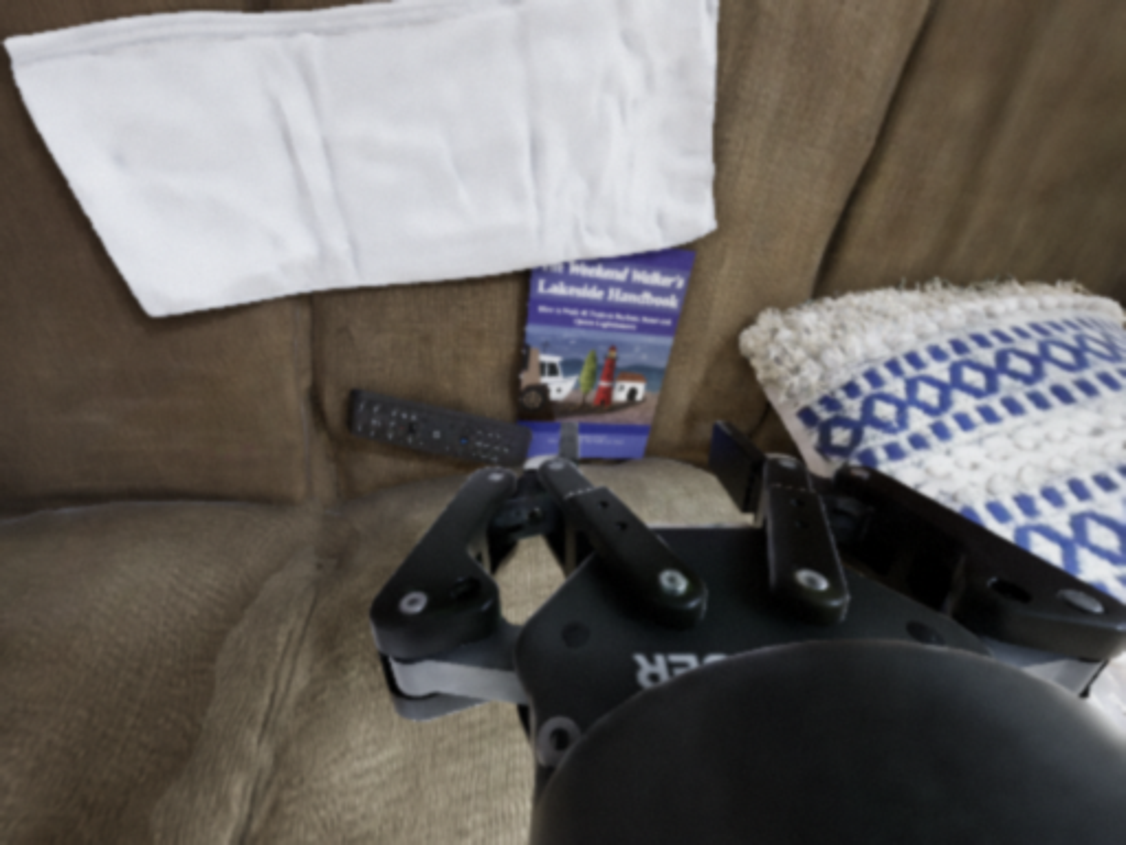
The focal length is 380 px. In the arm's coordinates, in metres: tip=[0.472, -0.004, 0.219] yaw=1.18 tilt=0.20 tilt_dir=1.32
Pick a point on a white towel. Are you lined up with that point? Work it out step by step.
White towel: at (451, 115)
Spot straight below the gripper: (557, 349)
Gap right in the picture ≈ -0.080 m
Gap up in the picture ≈ 0.183 m
Picture right, in the arm's axes = (cos(yaw), sin(yaw)) = (cos(1.18), sin(1.18)) = (0.381, 0.925)
Picture up, in the arm's axes = (-sin(yaw), cos(yaw)) = (-0.925, 0.381)
Move = gap right × picture right + gap up × picture up = -0.080 × (0.381, 0.925) + 0.183 × (-0.925, 0.381) = (-0.200, -0.004) m
Goal = tip + move = (0.472, -0.004) + (-0.200, -0.004) = (0.272, -0.008) m
Length of the move = √((-0.200)² + (-0.004)²) = 0.200 m
Lined up (within 0.02 m)? 0.200 ≥ 0.02, so no
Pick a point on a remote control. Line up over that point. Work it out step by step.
Remote control: at (401, 421)
Spot straight below the gripper: (557, 349)
Gap right in the picture ≈ -0.156 m
Gap up in the picture ≈ -0.061 m
Picture right, in the arm's axes = (cos(yaw), sin(yaw)) = (cos(1.18), sin(1.18)) = (0.381, 0.925)
Picture up, in the arm's axes = (-sin(yaw), cos(yaw)) = (-0.925, 0.381)
Move = gap right × picture right + gap up × picture up = -0.156 × (0.381, 0.925) + (-0.061) × (-0.925, 0.381) = (-0.003, -0.168) m
Goal = tip + move = (0.472, -0.004) + (-0.003, -0.168) = (0.469, -0.172) m
Length of the move = √((-0.003)² + (-0.168)²) = 0.168 m
Lined up to begin with (within 0.02 m)? 0.168 ≥ 0.02, so no
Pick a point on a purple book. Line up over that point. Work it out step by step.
Purple book: at (566, 364)
Spot straight below the gripper: (557, 349)
Gap right in the picture ≈ 0.010 m
Gap up in the picture ≈ -0.016 m
Picture right, in the arm's axes = (cos(yaw), sin(yaw)) = (cos(1.18), sin(1.18)) = (0.381, 0.925)
Picture up, in the arm's axes = (-sin(yaw), cos(yaw)) = (-0.925, 0.381)
Move = gap right × picture right + gap up × picture up = 0.010 × (0.381, 0.925) + (-0.016) × (-0.925, 0.381) = (0.019, 0.003) m
Goal = tip + move = (0.472, -0.004) + (0.019, 0.003) = (0.491, -0.001) m
Length of the move = √(0.019² + 0.003²) = 0.019 m
Lined up to begin with (within 0.02 m)? 0.019 < 0.02, so yes
